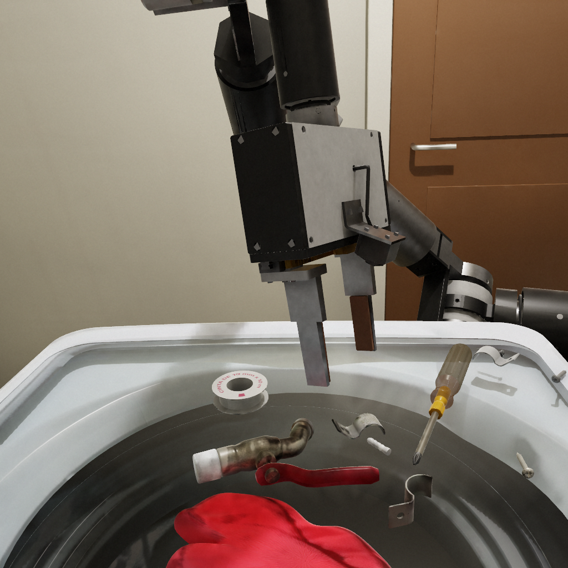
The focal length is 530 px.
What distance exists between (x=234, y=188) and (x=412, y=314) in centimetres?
75.4

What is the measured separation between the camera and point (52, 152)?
1.799 metres

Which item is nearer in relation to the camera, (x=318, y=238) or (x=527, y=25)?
(x=318, y=238)

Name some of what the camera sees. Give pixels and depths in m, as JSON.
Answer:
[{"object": "silver clamp", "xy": [371, 420], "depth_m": 0.450}, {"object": "white thread tape spool", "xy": [253, 395], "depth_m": 0.491}, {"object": "screwdriver", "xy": [455, 358], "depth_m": 0.530}, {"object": "metal valve tap", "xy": [217, 463], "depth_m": 0.397}, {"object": "metal pipe clamp", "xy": [420, 486], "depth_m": 0.380}]

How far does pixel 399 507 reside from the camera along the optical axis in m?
0.351

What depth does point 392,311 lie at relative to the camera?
1.863m

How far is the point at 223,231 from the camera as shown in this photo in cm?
184.2

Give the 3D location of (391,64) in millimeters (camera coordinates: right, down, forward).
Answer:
(316, -643, 1555)

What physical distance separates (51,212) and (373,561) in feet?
6.077

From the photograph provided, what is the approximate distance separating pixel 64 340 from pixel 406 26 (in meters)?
1.320

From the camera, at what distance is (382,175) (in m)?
0.429

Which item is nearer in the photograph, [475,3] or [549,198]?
[475,3]

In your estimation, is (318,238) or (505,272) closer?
(318,238)

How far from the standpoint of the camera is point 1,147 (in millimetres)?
1812

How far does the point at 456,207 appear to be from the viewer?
1.686 m

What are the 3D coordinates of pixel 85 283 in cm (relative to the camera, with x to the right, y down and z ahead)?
(-74.5, -0.1, 198.7)

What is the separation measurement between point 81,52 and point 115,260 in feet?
2.277

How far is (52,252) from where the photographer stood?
6.397 ft
